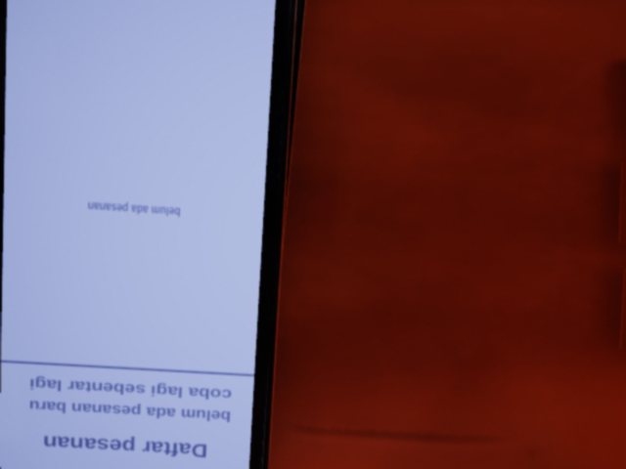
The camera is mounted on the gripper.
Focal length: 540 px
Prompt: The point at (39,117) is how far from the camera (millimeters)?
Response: 137 mm.

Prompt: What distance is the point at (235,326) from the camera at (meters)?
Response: 0.143 m.

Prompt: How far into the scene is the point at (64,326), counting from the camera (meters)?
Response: 0.142 m.

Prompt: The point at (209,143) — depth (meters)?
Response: 0.138 m.

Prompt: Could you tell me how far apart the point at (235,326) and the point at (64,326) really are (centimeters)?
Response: 4.5 cm.

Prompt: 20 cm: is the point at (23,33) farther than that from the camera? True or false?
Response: False.

